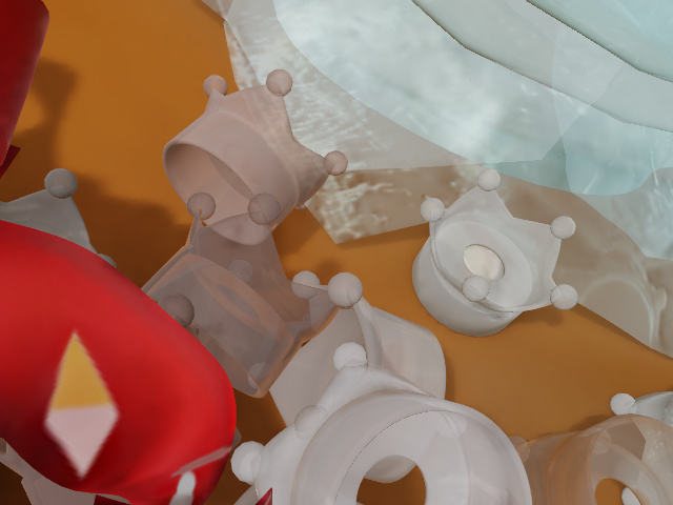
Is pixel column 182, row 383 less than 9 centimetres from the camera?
yep

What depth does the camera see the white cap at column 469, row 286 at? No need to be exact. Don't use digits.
fourteen centimetres

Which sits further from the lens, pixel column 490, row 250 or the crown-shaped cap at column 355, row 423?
pixel column 490, row 250

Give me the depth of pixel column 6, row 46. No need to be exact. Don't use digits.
seven centimetres

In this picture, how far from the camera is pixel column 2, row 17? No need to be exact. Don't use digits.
seven centimetres

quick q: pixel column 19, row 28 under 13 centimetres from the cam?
yep

